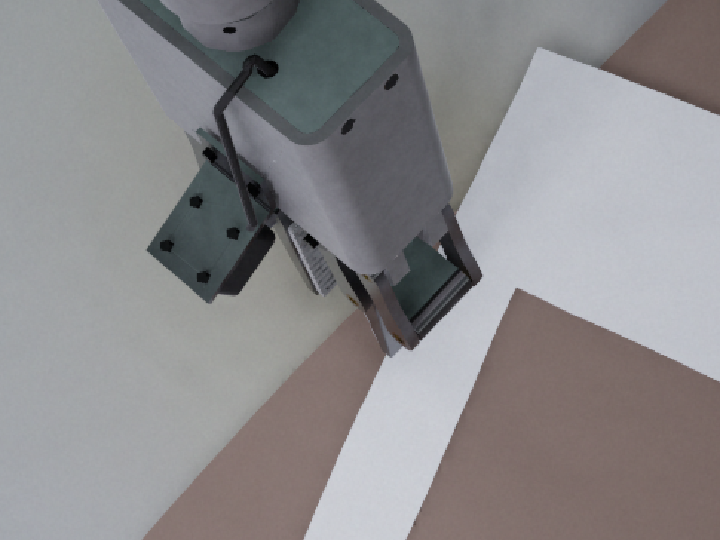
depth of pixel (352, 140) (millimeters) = 724
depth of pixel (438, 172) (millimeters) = 781
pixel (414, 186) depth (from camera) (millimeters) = 775
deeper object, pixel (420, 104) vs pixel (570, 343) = pixel (570, 343)
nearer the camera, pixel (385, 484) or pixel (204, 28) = pixel (204, 28)
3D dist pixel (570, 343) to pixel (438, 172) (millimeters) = 167
